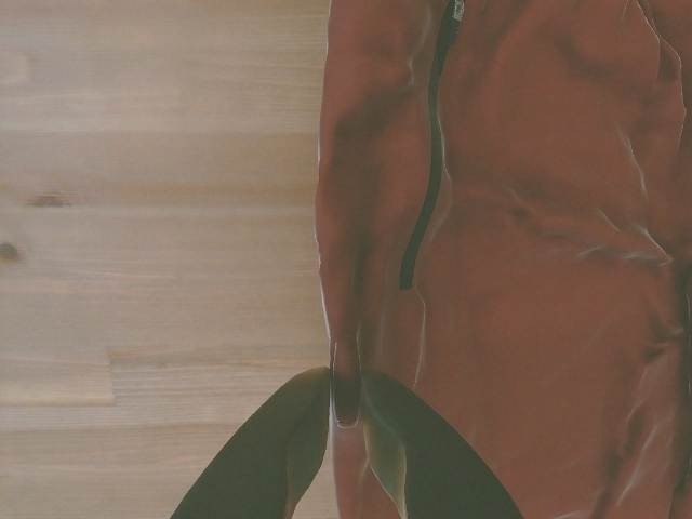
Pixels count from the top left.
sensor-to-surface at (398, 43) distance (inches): 5.9
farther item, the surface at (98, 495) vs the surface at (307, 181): surface at (98, 495)
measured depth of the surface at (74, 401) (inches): 10.6
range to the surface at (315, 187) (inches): 9.5
